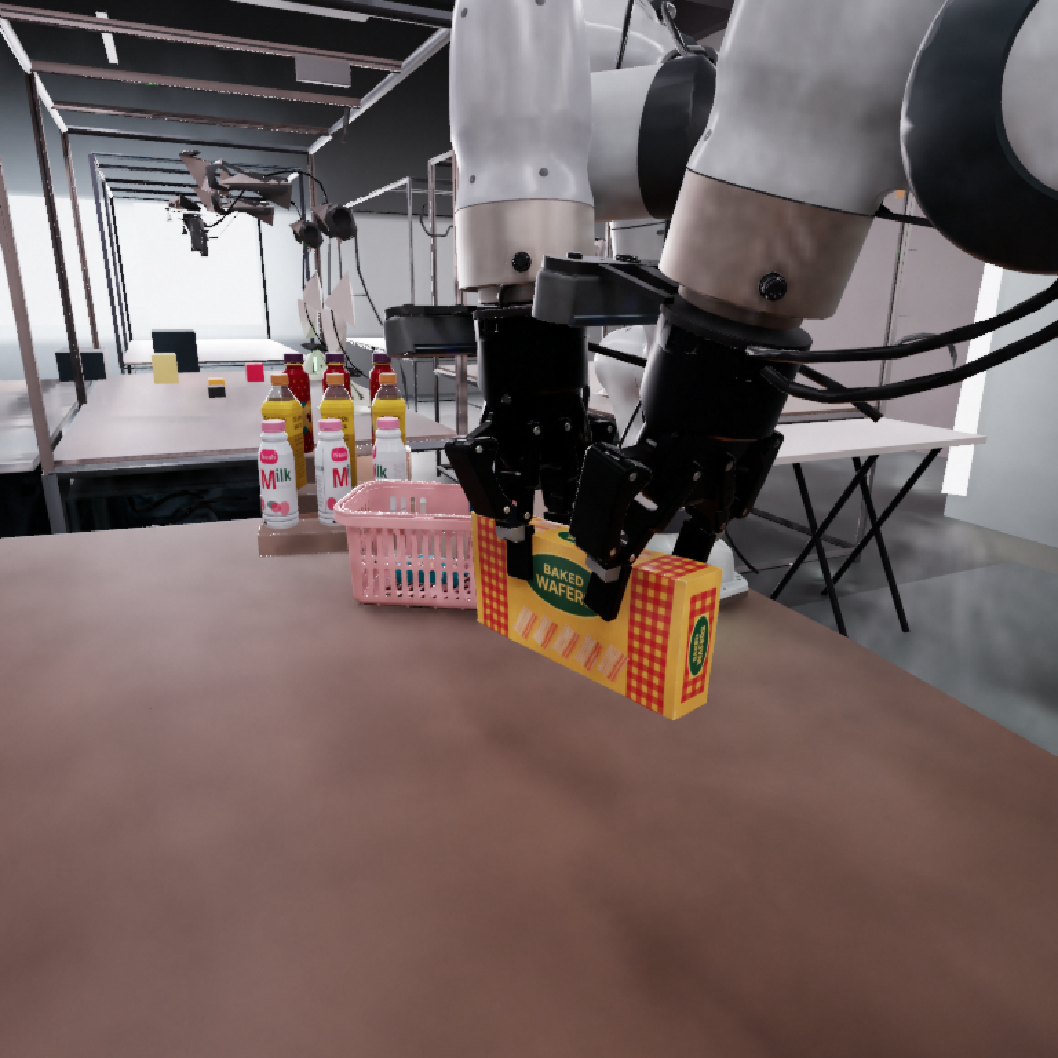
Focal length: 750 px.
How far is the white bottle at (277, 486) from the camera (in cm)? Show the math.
True span ≈ 19.1 cm
Opposite edges: (272, 420), (281, 528)
Apparent span = √((281 − 272)² + (528 − 420)²) = 108 px
Depth = focal length × true span / apparent span = 750 × 19.1 / 108 = 132.6 cm
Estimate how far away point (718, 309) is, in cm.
35.1
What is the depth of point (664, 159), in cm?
48.8
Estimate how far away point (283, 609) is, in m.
1.12
